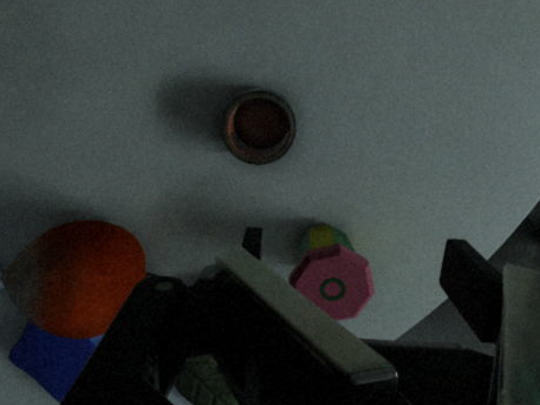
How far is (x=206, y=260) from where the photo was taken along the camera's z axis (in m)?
0.30

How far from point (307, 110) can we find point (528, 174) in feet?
0.53

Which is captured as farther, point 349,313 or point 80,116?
point 80,116

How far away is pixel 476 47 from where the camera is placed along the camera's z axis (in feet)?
0.79

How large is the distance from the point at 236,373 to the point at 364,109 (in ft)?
0.64

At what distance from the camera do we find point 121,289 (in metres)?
0.25

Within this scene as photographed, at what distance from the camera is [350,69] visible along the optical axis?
9.76 inches

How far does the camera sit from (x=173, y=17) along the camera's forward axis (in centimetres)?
24.2

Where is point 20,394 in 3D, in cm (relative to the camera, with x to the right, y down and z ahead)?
(-21.1, 16.2, 35.4)

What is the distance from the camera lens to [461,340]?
1080 mm

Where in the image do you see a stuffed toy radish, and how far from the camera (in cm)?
(73,294), 23.3 cm

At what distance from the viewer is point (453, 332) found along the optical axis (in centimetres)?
110.8

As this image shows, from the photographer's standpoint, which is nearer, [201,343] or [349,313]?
[201,343]

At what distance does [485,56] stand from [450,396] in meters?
0.23

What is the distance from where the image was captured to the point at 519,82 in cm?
24.6

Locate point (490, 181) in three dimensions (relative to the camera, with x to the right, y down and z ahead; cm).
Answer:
(15.5, -1.5, 27.0)

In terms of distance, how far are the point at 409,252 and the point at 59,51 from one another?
27.8cm
